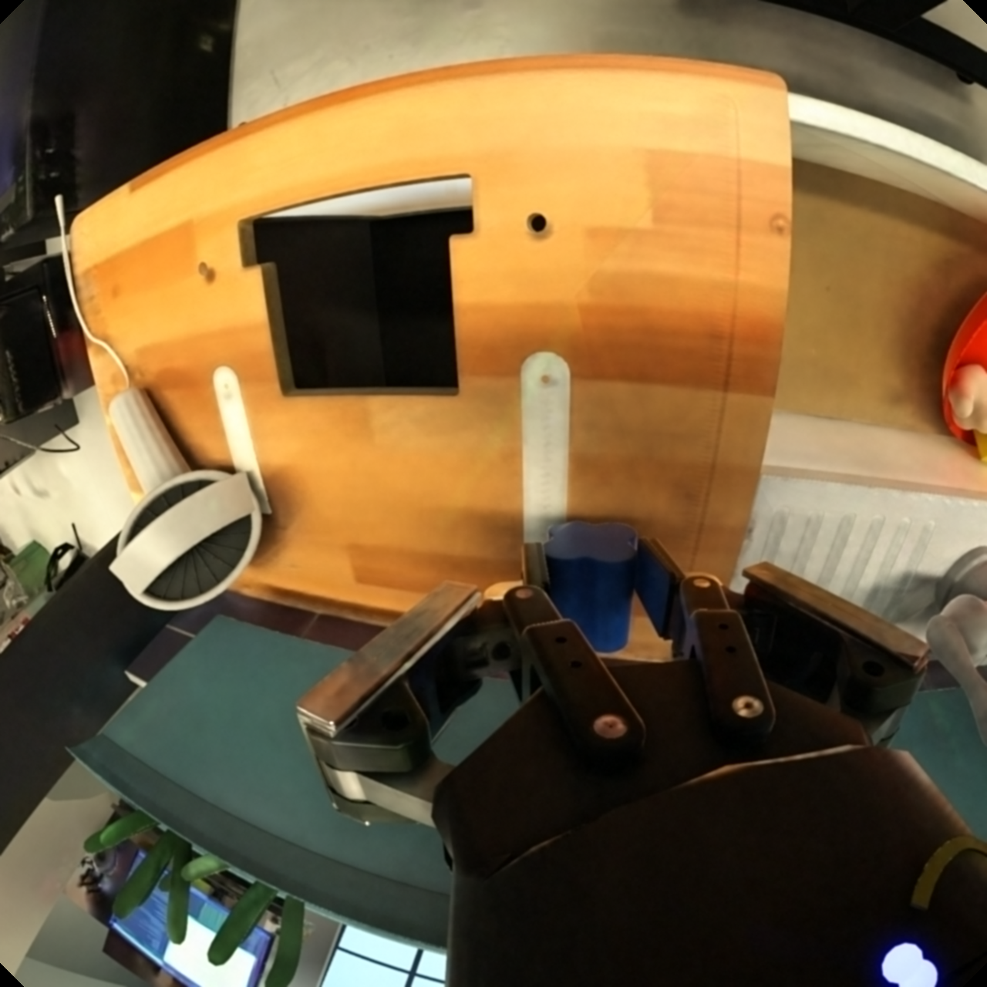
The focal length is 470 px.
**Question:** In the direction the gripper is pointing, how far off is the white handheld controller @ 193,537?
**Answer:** 24mm

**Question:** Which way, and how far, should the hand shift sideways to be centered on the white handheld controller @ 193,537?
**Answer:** Left: 184mm

